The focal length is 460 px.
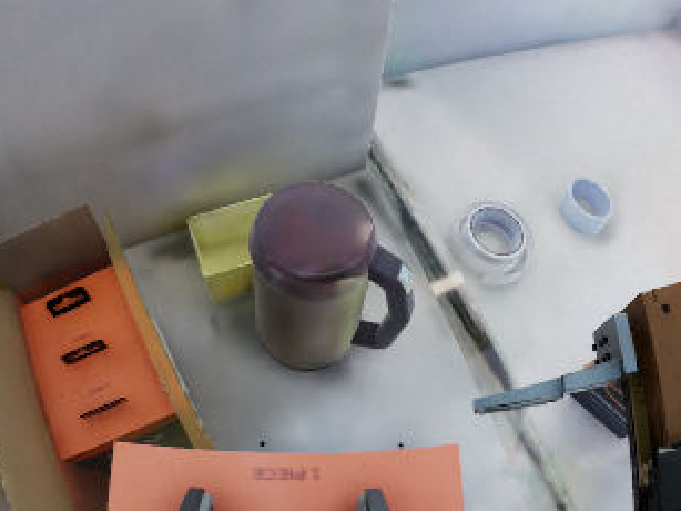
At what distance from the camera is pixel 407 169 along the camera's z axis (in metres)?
0.746

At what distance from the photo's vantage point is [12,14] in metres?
0.284

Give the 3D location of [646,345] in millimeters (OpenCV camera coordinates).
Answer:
(134, 41, 167)

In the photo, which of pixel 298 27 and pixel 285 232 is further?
pixel 298 27

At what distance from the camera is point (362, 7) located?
0.473 meters

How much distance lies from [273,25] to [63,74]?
0.227 metres

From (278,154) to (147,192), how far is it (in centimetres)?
18.5

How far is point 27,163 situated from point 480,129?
0.749m

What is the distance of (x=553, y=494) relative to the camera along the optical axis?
486 mm

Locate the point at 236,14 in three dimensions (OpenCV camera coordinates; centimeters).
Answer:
(-10.2, -24.3, 40.8)

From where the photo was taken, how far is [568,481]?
0.496 meters

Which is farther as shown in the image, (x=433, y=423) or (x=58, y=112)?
(x=433, y=423)

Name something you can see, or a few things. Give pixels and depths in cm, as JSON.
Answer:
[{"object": "packed box", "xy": [94, 363], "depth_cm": 34.5}, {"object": "brown carton", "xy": [83, 489], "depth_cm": 30.7}, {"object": "jug", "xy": [333, 323], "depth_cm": 44.3}]

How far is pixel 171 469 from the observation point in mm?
122

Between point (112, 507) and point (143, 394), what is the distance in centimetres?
24.6

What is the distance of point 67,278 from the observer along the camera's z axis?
38.5 cm

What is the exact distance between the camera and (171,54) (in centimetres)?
40.9

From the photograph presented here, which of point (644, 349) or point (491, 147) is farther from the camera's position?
point (491, 147)
